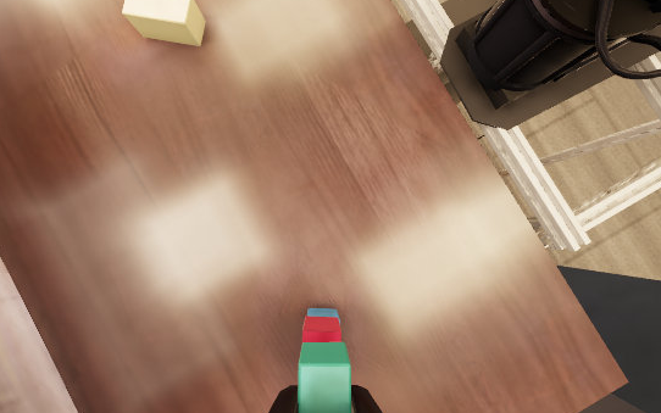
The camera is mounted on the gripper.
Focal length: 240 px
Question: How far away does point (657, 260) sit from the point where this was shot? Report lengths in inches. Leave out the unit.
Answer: 39.6

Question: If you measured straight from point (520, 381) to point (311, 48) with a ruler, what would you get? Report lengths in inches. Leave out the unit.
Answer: 15.2

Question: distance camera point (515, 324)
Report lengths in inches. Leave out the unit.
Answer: 9.3

